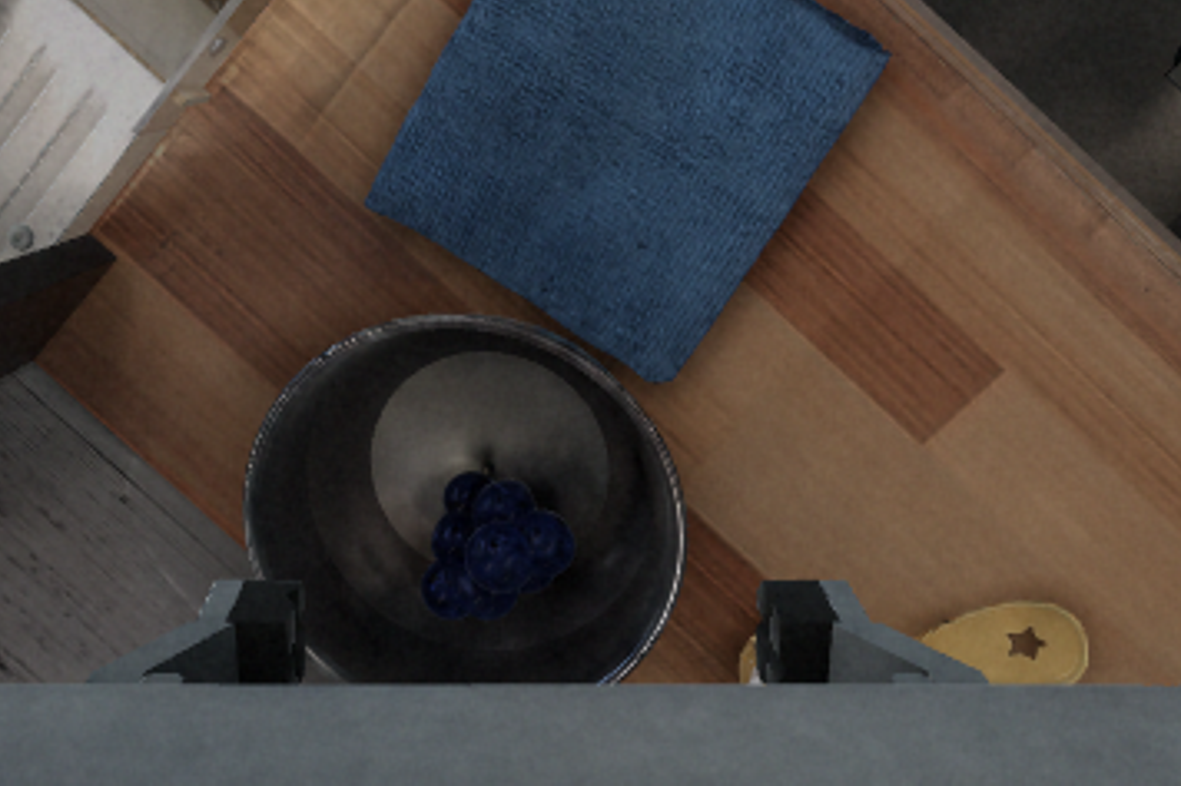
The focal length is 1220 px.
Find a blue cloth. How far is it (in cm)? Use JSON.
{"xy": [525, 157], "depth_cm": 33.4}
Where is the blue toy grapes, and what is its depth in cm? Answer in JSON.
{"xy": [472, 562], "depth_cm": 33.4}
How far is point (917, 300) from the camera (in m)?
0.334
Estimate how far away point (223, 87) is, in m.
0.349
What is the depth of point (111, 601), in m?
0.321
